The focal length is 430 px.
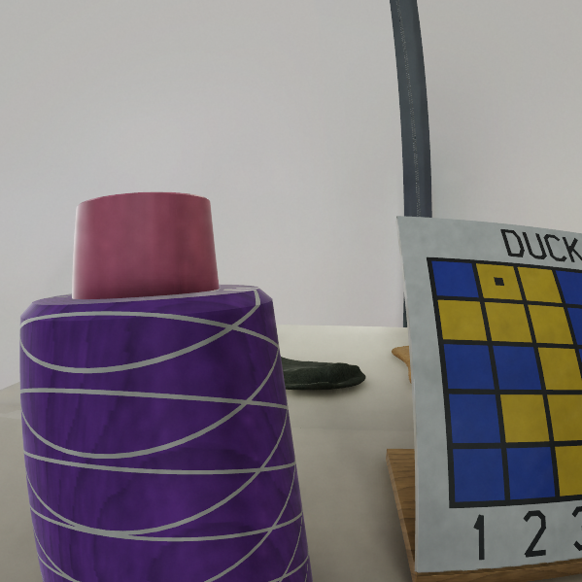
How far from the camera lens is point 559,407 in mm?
126

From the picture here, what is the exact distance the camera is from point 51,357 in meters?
0.052

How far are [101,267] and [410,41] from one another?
950 mm

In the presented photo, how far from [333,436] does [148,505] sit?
18.3cm

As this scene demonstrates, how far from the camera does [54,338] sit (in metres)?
0.052

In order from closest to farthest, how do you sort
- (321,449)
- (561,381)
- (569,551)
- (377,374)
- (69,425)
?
(69,425)
(569,551)
(561,381)
(321,449)
(377,374)

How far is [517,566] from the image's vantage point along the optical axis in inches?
3.85

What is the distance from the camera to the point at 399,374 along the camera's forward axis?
352 mm

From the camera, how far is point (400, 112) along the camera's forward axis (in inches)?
31.88

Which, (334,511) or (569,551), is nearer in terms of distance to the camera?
(569,551)

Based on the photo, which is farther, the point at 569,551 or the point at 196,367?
the point at 569,551

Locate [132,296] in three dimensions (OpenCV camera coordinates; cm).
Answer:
(-2.3, 0.0, 6.1)

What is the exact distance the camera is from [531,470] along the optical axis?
115 mm

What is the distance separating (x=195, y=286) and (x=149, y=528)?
0.037 m

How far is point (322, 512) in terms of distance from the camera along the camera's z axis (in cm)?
14.7

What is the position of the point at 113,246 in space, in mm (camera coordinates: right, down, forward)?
(-27, -7, 61)
